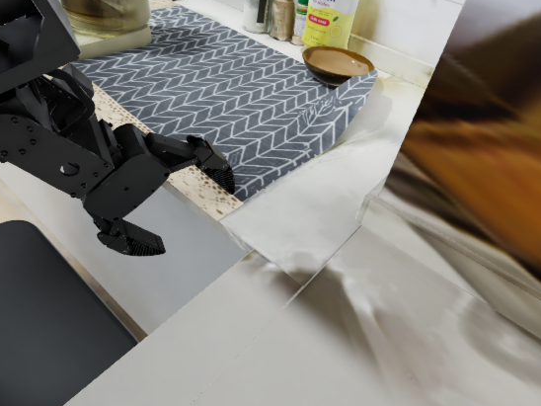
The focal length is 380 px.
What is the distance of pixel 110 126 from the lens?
355 mm

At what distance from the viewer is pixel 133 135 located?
35.5 cm

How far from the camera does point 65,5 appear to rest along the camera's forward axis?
0.642 meters

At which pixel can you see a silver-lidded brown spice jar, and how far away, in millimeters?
(285, 34), 819 millimeters

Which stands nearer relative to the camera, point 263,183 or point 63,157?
point 63,157

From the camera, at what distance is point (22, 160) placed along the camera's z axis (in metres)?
0.270

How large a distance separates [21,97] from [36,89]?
0.036 m

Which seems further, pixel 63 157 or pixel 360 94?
pixel 360 94

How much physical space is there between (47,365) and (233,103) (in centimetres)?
63.1

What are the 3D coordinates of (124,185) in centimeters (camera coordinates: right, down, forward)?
(-13.7, -1.7, 35.2)

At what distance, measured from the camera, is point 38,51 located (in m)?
0.234

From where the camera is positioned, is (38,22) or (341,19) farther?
(341,19)

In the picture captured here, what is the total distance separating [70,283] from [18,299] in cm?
10.6

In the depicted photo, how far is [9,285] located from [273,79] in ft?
2.463

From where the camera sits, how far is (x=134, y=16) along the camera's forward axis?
2.212ft

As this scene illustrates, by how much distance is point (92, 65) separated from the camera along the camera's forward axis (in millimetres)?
639

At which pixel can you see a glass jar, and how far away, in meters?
(258, 17), 0.797 meters

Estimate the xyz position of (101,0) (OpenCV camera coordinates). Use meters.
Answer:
(-0.288, -0.345, 0.629)

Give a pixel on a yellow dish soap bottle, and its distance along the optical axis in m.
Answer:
(340, 2), 0.701 m

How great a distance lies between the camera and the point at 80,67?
0.628 m
